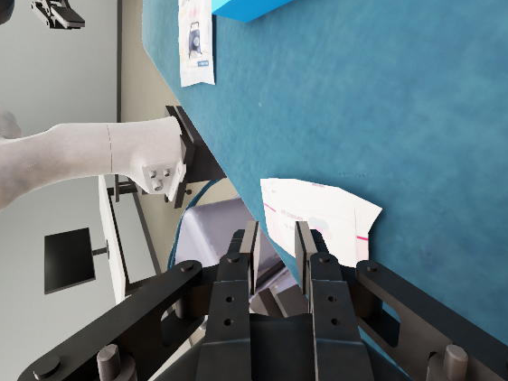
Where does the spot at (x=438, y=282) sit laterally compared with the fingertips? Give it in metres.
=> 0.124 m to the right
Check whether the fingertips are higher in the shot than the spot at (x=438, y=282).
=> Yes
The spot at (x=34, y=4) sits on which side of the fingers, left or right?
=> Left
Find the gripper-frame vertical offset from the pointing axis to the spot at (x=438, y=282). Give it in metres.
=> 0.056 m down
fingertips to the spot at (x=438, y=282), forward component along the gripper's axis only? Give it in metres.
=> 0.040 m
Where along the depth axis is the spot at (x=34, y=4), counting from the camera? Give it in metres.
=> 0.345 m
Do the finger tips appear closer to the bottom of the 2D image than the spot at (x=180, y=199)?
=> Yes
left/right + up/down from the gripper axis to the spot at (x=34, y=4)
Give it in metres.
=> 0.311 m to the left, 0.204 m up
